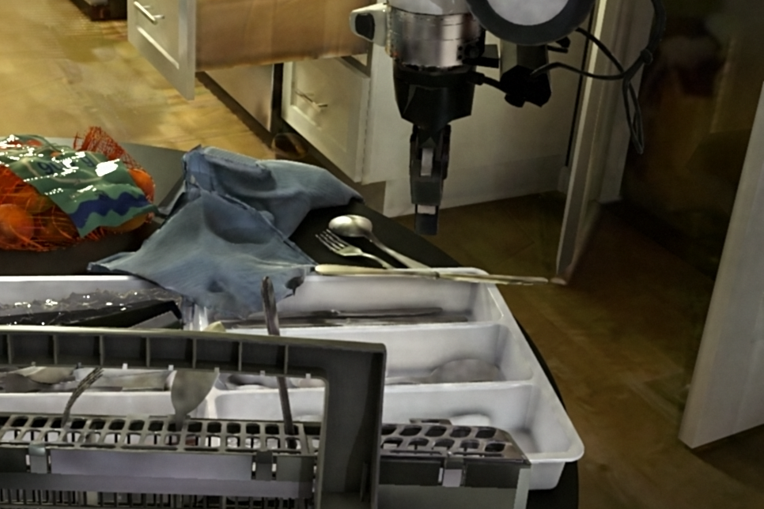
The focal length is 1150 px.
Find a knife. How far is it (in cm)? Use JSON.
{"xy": [332, 270], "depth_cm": 109.2}
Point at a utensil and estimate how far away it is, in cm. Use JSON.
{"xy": [23, 386], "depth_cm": 94.0}
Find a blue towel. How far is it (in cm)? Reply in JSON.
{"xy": [198, 257], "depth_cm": 107.9}
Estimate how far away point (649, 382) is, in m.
2.32
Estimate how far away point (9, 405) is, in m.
0.90
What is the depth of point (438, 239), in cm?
284.2
